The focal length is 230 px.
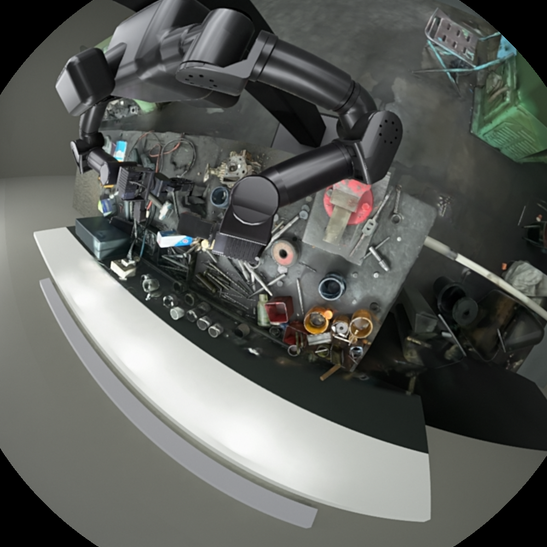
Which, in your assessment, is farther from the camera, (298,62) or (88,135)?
(88,135)

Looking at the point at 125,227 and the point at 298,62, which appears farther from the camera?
the point at 125,227

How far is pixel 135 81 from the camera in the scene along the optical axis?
25.2cm

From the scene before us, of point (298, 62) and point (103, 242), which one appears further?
point (103, 242)

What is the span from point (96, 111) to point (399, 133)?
0.809m

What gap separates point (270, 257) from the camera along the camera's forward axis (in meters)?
0.814

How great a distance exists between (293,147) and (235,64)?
131.7 centimetres

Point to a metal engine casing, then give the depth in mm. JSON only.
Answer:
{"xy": [234, 170], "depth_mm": 718}

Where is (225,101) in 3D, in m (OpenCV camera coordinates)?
(-0.129, -0.458, 0.471)

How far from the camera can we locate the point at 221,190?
76.7cm

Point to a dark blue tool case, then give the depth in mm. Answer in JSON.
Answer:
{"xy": [115, 243], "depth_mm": 947}

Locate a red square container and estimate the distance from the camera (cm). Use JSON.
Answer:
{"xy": [277, 308], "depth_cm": 85.2}

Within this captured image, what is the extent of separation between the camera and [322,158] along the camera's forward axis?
33.9 cm

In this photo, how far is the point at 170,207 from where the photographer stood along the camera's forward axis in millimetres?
916

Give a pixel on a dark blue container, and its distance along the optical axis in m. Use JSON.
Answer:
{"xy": [336, 289], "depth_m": 0.709}

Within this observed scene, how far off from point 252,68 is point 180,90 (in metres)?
0.207

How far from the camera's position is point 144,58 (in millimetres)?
208

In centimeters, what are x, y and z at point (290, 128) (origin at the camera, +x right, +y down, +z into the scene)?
(9.2, -79.8, 106.9)

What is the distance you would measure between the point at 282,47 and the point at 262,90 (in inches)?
21.96

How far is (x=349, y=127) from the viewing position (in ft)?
1.086

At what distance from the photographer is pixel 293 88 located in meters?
0.274
